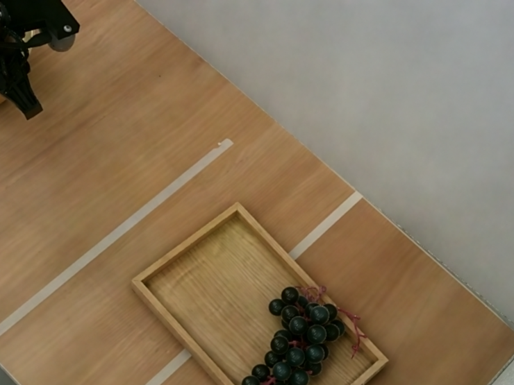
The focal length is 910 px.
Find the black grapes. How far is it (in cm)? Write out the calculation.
Pixel: (284, 349)
Edges: (241, 380), (338, 308)
Size in the image = sqrt((338 - 241)**2 + (380 - 308)**2) = 121 px
Actual size ~ 13.7 cm
Distance = focal length * actual size / size in the image = 910 * 13.7 / 121 = 103.0 cm
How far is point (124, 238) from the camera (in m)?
1.063
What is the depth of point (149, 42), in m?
1.177
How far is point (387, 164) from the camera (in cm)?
103.6
